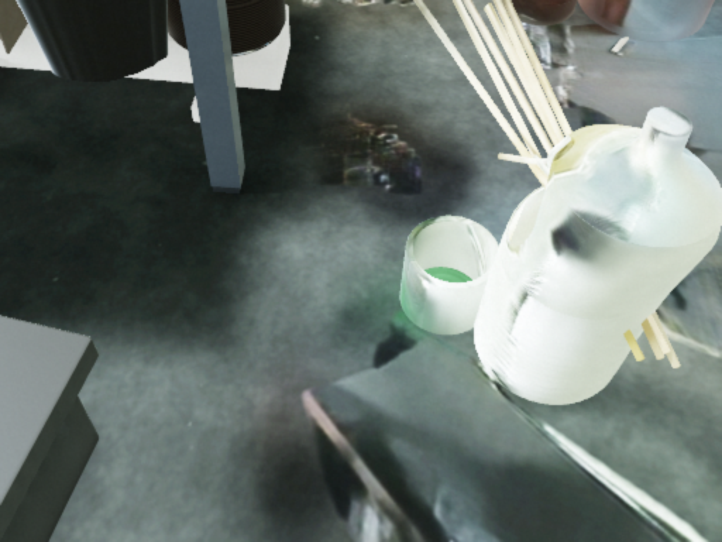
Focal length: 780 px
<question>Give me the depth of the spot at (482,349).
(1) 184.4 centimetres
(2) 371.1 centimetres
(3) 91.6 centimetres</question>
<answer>(3)</answer>
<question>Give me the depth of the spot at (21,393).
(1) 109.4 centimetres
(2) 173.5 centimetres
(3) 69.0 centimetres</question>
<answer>(3)</answer>
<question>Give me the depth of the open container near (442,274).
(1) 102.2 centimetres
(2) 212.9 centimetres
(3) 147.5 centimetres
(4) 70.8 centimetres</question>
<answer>(1)</answer>
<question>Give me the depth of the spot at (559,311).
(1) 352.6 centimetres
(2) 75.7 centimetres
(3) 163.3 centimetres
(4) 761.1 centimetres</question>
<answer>(2)</answer>
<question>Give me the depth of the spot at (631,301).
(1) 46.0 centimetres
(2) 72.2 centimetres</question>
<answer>(2)</answer>
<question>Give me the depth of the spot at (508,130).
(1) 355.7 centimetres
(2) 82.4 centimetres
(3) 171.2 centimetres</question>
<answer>(2)</answer>
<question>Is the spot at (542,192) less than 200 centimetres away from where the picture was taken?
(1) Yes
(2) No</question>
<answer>(1)</answer>
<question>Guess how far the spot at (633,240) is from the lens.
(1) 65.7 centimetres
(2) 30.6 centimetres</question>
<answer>(1)</answer>
